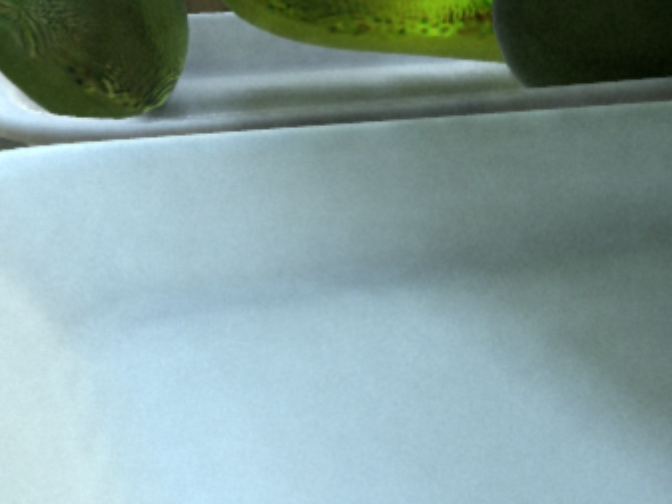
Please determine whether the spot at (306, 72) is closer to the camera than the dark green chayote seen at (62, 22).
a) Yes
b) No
b) No
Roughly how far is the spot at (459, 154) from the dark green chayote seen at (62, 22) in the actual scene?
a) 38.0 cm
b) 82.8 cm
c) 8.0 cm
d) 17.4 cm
c) 8.0 cm
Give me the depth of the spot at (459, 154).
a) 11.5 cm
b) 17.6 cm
a) 11.5 cm
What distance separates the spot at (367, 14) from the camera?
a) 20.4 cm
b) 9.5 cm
a) 20.4 cm
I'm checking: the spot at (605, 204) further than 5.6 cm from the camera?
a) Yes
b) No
a) Yes
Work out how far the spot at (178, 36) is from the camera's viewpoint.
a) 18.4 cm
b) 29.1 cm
a) 18.4 cm
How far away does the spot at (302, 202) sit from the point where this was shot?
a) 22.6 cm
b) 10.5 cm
b) 10.5 cm
